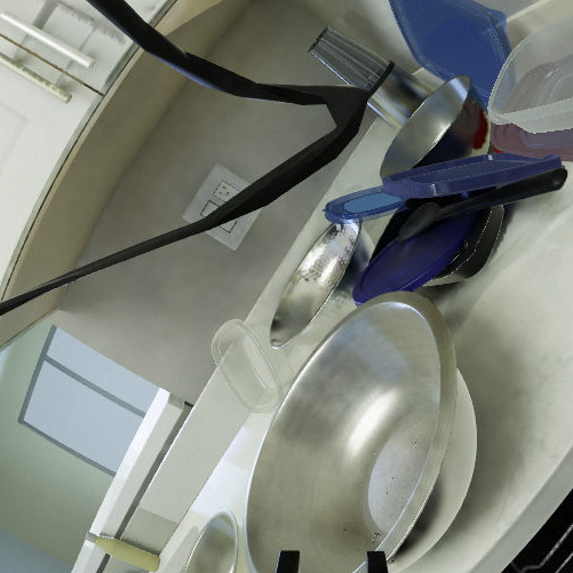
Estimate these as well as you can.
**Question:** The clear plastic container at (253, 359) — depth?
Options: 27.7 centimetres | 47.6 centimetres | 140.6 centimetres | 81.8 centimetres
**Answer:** 81.8 centimetres

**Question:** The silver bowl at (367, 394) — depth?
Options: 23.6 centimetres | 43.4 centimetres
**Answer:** 43.4 centimetres

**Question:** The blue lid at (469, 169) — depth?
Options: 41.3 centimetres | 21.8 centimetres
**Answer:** 41.3 centimetres

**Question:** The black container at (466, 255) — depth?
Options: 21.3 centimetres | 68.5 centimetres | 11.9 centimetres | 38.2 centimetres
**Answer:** 38.2 centimetres

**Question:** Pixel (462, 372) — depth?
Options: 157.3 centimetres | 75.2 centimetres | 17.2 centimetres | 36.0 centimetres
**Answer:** 36.0 centimetres

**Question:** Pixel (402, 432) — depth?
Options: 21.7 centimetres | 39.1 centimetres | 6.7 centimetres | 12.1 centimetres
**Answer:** 39.1 centimetres

